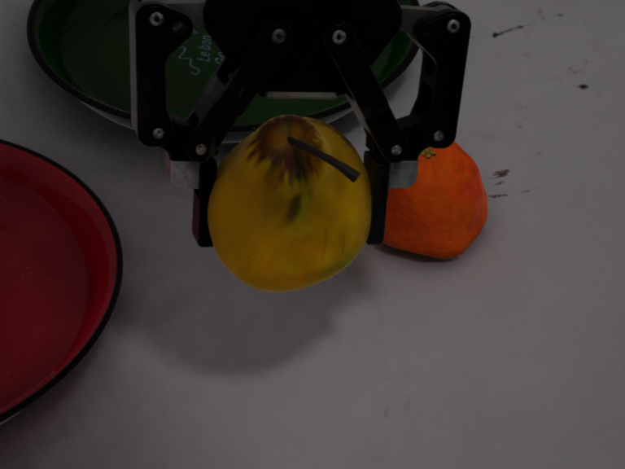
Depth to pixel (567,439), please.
about 72.7 cm
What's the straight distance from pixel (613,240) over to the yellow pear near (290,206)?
about 23.2 cm
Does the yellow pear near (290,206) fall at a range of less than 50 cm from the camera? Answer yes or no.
no
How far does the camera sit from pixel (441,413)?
about 73.9 cm
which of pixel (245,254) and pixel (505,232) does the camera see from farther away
pixel (505,232)
